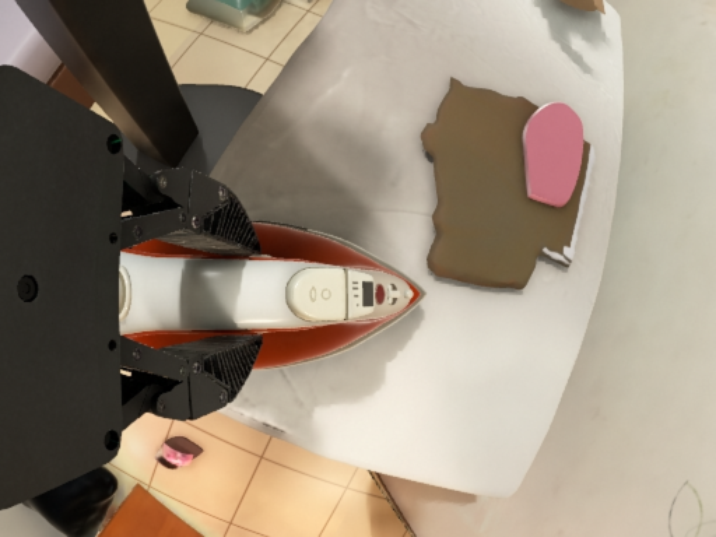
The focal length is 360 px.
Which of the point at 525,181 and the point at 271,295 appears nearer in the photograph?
the point at 271,295

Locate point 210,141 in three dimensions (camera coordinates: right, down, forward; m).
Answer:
(-0.455, -0.390, 0.989)

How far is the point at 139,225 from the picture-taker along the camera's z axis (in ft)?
0.308

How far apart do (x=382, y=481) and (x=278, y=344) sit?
1046 mm

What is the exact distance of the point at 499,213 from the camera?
1.122 feet

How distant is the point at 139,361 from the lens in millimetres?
91

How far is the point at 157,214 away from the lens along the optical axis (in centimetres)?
10.3

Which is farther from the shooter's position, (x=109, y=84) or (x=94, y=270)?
(x=109, y=84)

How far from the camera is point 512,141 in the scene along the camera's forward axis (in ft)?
1.175

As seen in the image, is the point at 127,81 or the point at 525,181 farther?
the point at 127,81

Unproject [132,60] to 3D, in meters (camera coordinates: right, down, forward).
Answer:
(-0.430, -0.395, 0.503)

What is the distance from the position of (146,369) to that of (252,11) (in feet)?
5.486

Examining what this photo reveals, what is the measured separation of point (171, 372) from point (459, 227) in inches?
11.23

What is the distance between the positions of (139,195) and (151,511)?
4.898 feet

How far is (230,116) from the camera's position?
3.305ft

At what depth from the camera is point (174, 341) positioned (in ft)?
0.683

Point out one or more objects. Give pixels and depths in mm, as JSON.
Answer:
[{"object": "pink folded cloth", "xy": [548, 132], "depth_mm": 367}]

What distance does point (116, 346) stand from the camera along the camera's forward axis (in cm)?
6.8
